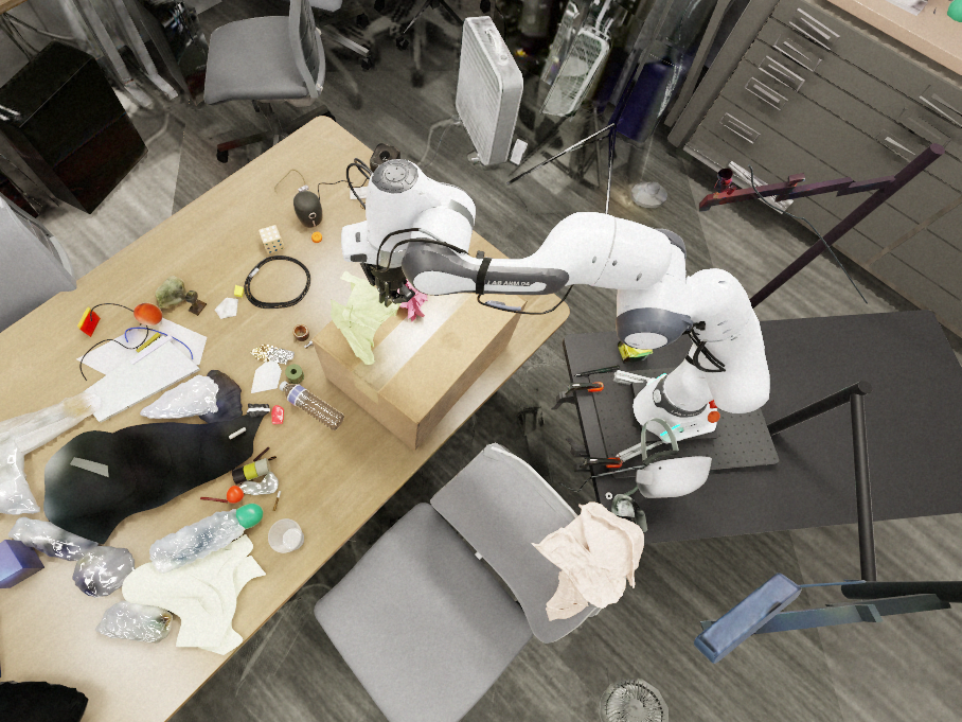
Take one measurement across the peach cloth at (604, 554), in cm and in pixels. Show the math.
True size ≈ 18.3 cm
Edges: (556, 565), (643, 546)
Apparent size = √((643 − 556)² + (565 − 546)²) = 89 px
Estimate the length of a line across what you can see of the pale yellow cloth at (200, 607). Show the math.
True size ≈ 22.9 cm
Edges: (188, 564), (213, 651)
Apparent size = √((213 − 188)² + (651 − 564)²) = 91 px
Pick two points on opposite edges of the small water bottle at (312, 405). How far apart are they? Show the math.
True size ≈ 20.3 cm
Edges: (283, 386), (341, 424)
Apparent size = √((341 − 283)² + (424 − 386)²) = 69 px
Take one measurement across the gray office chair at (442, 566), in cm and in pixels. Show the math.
True size ≈ 51.5 cm
Edges: (403, 515), (514, 658)
Apparent size = √((514 − 403)² + (658 − 515)²) = 181 px
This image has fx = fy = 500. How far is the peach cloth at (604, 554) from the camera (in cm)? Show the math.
Depth = focal length × true size ÷ apparent size = 500 × 18.3 ÷ 89 = 102.8 cm
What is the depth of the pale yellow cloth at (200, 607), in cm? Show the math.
Depth = focal length × true size ÷ apparent size = 500 × 22.9 ÷ 91 = 125.8 cm
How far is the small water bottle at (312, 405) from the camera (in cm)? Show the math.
Depth = focal length × true size ÷ apparent size = 500 × 20.3 ÷ 69 = 147.1 cm
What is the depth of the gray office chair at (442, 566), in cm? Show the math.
Depth = focal length × true size ÷ apparent size = 500 × 51.5 ÷ 181 = 142.3 cm
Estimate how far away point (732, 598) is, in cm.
201.0
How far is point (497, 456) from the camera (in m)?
1.111
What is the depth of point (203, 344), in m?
1.547
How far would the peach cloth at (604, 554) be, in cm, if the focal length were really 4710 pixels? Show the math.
Depth = focal length × true size ÷ apparent size = 4710 × 18.3 ÷ 89 = 968.5 cm
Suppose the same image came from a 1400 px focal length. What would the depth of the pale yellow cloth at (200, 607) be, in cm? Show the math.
Depth = focal length × true size ÷ apparent size = 1400 × 22.9 ÷ 91 = 352.3 cm
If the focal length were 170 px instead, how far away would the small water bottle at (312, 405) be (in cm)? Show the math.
Depth = focal length × true size ÷ apparent size = 170 × 20.3 ÷ 69 = 50.0 cm
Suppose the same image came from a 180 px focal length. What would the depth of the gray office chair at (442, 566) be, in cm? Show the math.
Depth = focal length × true size ÷ apparent size = 180 × 51.5 ÷ 181 = 51.2 cm
